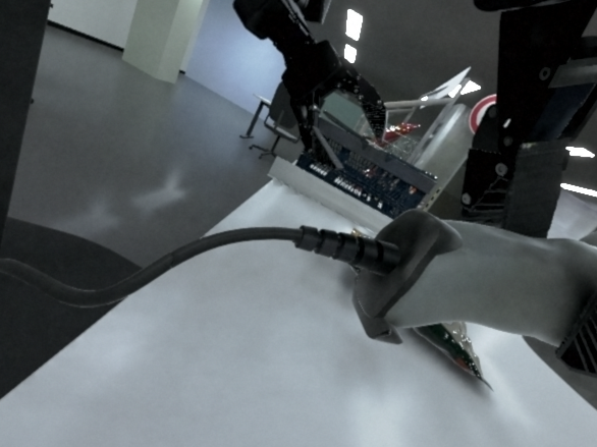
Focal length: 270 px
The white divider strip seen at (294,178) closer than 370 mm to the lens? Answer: No.
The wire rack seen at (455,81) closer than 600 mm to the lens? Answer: No.
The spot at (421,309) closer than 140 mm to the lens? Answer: Yes.
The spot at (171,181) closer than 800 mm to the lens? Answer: No.
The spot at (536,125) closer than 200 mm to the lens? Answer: Yes.
